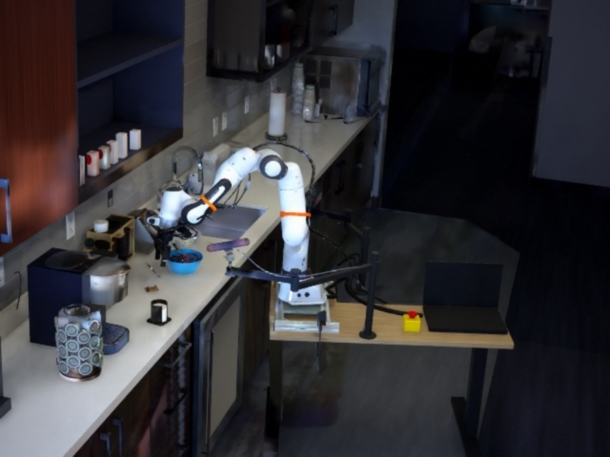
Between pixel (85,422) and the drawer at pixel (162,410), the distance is 0.71 m.
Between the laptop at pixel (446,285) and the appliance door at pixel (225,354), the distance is 1.06 m.
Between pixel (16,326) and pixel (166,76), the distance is 1.27 m.
